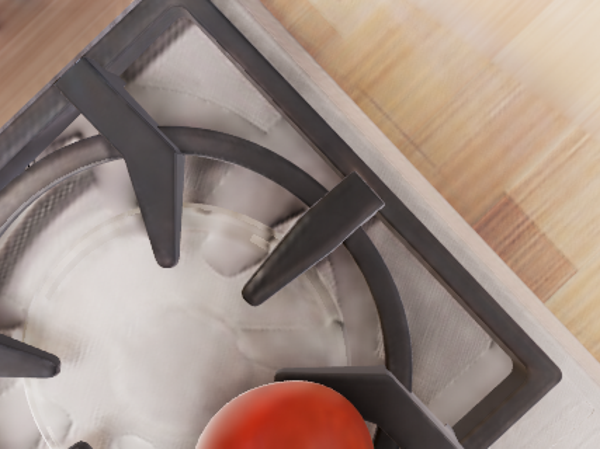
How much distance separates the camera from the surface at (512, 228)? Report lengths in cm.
19.6 centimeters
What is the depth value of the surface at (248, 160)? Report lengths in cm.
16.8 centimeters
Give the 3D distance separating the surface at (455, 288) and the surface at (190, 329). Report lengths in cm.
6.5 centimeters
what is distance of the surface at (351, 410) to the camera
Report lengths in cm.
16.1 centimeters
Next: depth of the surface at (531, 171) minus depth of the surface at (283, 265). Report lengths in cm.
3.2 centimeters
